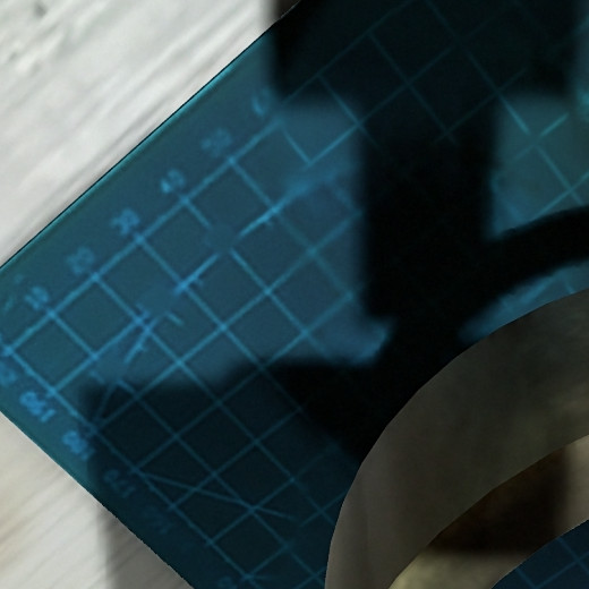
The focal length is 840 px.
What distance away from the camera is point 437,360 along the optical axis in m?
0.150

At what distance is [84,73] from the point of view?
0.137 m

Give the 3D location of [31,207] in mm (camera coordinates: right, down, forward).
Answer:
(-45, -15, 144)

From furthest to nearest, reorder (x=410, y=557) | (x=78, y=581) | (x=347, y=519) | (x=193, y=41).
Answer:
(x=78, y=581)
(x=193, y=41)
(x=347, y=519)
(x=410, y=557)

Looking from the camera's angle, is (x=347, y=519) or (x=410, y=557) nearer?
(x=410, y=557)

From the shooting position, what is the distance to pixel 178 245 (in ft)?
0.470

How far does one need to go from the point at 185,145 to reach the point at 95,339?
0.124ft

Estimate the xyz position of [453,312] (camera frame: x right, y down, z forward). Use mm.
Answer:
(28, 3, 148)

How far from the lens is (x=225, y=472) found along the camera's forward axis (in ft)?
0.514

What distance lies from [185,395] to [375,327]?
0.119ft

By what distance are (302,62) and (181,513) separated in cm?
8.5

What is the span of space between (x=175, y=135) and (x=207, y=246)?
0.76 inches

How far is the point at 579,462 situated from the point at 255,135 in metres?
0.084

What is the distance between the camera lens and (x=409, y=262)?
0.145 metres

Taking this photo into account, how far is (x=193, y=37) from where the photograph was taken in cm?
13.5

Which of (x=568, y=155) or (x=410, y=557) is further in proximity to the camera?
(x=568, y=155)

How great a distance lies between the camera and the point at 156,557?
16.6 centimetres

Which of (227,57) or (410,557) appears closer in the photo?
(410,557)

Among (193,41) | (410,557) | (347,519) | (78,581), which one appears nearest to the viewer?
(410,557)

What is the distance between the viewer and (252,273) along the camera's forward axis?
0.145m

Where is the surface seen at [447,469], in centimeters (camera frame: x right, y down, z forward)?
(1.5, 1.7, 8.2)

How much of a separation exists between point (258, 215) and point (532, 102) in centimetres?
4.9

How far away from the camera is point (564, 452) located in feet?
0.233
